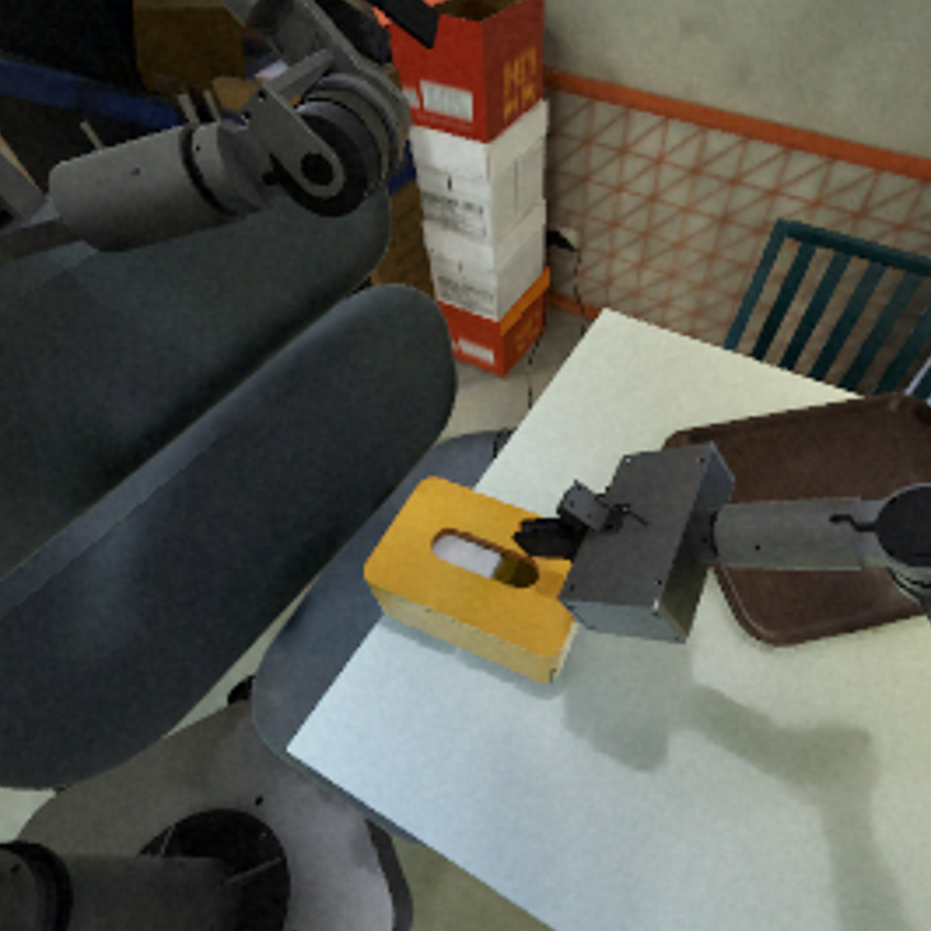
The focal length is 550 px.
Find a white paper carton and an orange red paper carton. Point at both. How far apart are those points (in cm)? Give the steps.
White paper carton: at (470, 169), depth ~ 131.6 cm
Orange red paper carton: at (467, 344), depth ~ 181.5 cm
Difference in the image plane ~ 31.7 cm
Depth difference = 181.5 - 131.6 = 49.9 cm
Distance = sqrt(difference in the image plane**2 + depth difference**2) = sqrt(31.7**2 + 49.9**2) = 59.1 cm
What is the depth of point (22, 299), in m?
0.491
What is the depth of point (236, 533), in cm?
71.6
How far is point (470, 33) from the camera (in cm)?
109.6
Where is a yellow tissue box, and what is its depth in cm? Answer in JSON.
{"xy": [540, 673], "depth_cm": 54.3}
